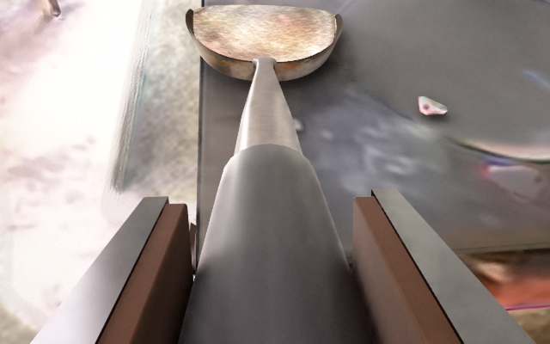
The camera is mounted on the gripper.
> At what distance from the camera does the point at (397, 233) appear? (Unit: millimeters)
66 millimeters
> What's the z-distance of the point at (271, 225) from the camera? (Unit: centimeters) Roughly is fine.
8 centimeters
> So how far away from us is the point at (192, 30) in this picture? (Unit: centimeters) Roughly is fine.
35 centimeters
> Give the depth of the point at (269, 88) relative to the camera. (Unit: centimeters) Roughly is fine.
21 centimeters
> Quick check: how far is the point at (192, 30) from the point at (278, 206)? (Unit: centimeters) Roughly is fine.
29 centimeters
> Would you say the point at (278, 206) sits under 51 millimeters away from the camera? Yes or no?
no
